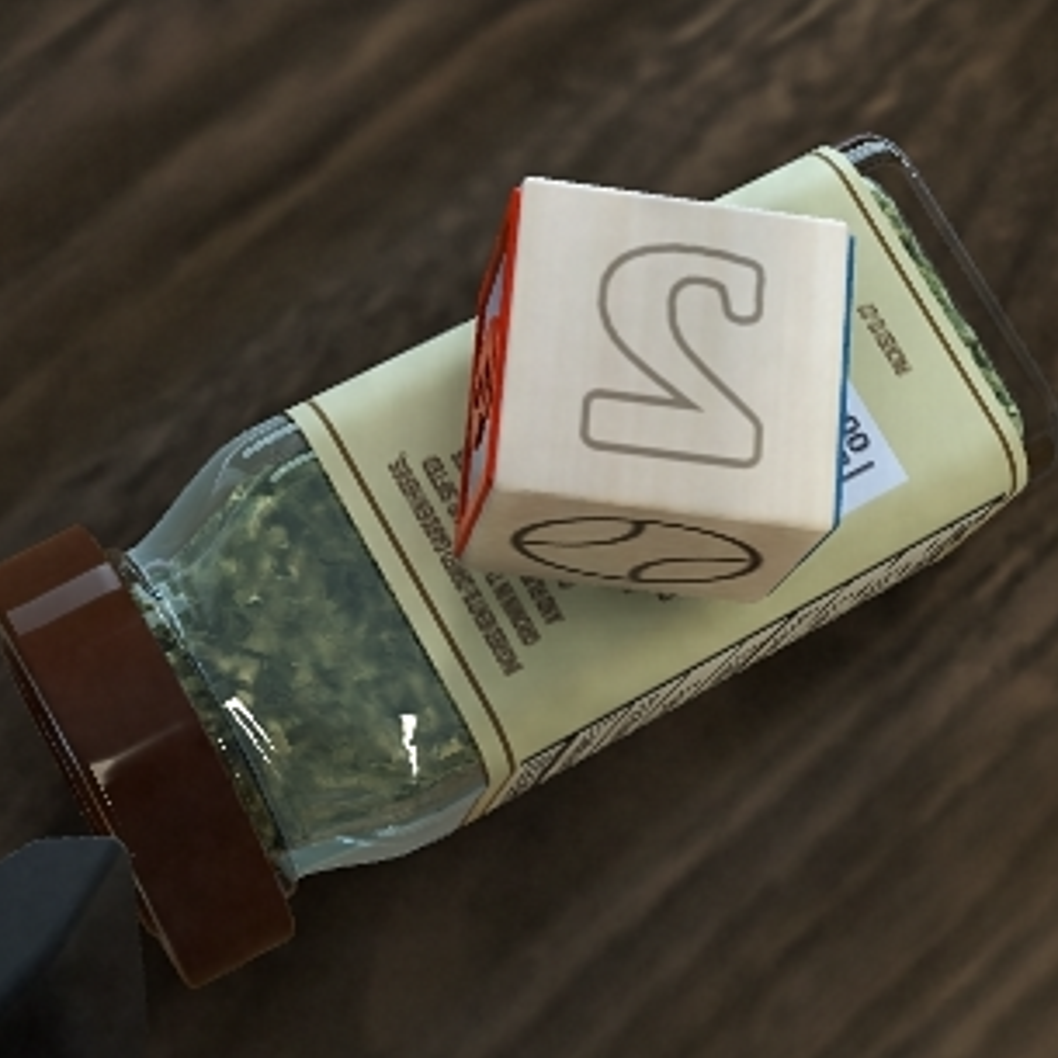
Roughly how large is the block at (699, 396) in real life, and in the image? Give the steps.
True size ~ 3.6 cm
Edge pixels: (471, 370), (845, 414)
Apparent size = sqrt((845 - 471)**2 + (414 - 370)**2) = 377 px
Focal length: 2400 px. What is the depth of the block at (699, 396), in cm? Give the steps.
Distance from the camera = focal length * true size / apparent size = 2400 * 3.6 / 377 = 22.9 cm
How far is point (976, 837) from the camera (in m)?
0.280
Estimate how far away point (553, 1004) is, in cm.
26.7
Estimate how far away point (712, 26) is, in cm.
30.2
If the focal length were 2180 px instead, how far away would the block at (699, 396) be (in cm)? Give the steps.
Distance from the camera = focal length * true size / apparent size = 2180 * 3.6 / 377 = 20.8 cm
